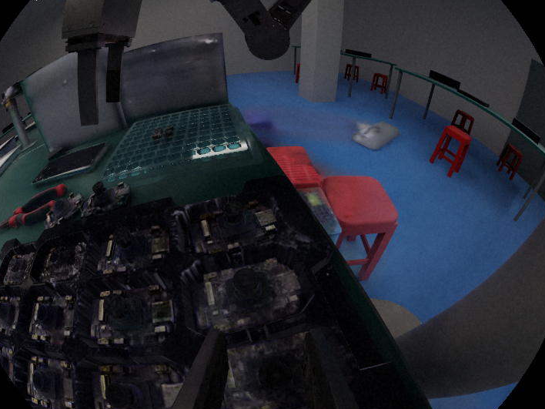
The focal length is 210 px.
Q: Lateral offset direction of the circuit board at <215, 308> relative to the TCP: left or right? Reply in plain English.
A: Relative to the gripper, the circuit board at <215, 308> is on the left.
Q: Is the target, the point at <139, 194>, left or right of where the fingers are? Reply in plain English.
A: To reach the point at <139, 194>, the hand has to go left.
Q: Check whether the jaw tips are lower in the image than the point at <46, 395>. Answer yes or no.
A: No.
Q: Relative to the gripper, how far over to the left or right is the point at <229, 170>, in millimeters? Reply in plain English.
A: Centering the tool tip on the point at <229, 170> calls for a sideways translation of 40 mm left.
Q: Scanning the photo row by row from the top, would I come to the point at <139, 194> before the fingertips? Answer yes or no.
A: Yes.
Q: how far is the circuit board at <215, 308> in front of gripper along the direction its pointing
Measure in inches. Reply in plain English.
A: For the fingertips to be even with the circuit board at <215, 308>, the arm must advance 1.5 in.
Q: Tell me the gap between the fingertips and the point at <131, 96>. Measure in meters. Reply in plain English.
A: The distance separating the point at <131, 96> from the fingertips is 0.444 m.
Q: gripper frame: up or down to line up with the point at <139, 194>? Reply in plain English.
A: For pointing at the point at <139, 194>, the required vertical shift in the gripper's frame is up.
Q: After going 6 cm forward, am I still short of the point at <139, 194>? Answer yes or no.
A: yes
